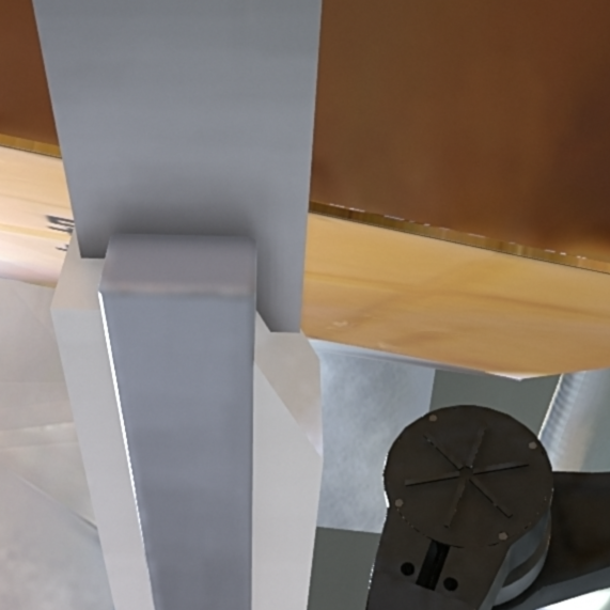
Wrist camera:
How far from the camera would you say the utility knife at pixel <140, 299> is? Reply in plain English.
The camera sees the utility knife at pixel <140, 299> at a depth of 0.047 m.
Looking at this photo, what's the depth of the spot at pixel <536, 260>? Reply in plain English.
Along the camera's viewing axis, the spot at pixel <536, 260> is 0.552 m out.
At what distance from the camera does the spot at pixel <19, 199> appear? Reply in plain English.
The depth at the spot at pixel <19, 199> is 0.613 m.
